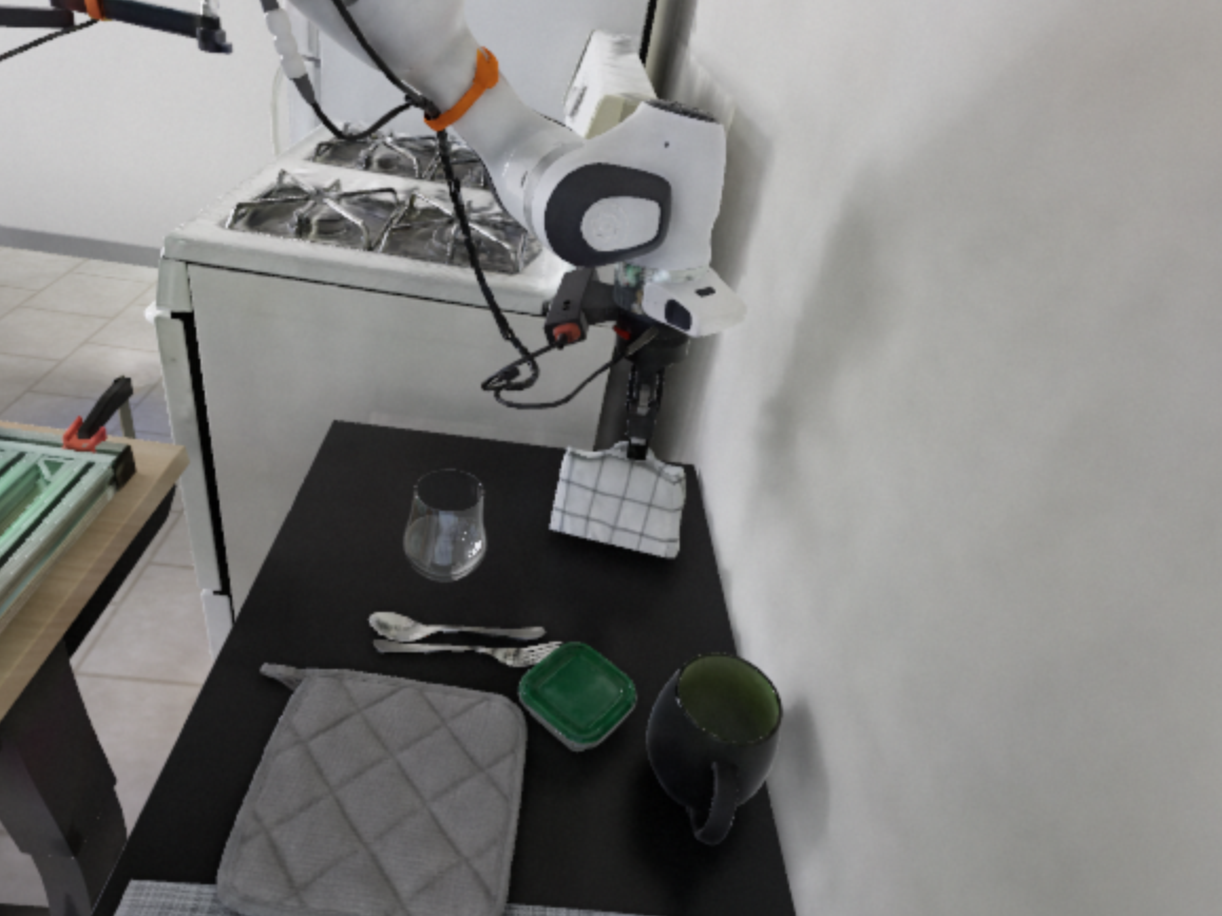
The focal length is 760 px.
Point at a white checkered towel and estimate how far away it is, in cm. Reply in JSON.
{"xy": [613, 486], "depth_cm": 85.0}
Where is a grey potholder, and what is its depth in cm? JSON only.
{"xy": [372, 788], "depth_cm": 59.9}
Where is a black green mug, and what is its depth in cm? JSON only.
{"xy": [722, 693], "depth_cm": 67.2}
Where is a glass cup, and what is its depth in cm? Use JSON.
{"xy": [433, 551], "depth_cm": 75.8}
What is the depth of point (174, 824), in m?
0.563
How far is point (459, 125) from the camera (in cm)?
64.5
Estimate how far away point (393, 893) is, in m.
0.539
